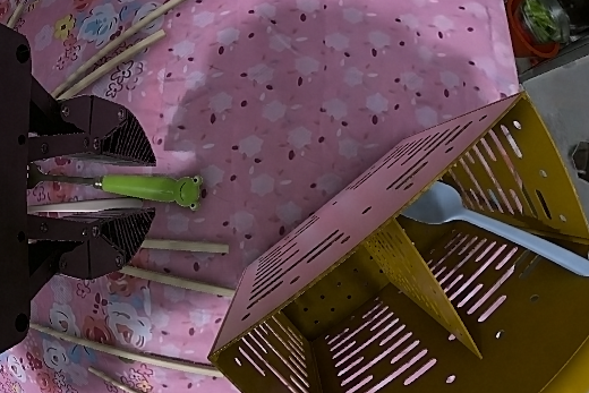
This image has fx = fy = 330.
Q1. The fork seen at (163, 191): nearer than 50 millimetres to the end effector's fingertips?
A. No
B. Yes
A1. B

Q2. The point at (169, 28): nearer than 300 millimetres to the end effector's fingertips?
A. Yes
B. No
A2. A

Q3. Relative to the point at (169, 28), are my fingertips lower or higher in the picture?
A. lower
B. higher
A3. A

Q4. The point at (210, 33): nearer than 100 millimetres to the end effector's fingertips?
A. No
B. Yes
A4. A

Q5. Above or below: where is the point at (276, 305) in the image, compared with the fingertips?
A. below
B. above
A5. A

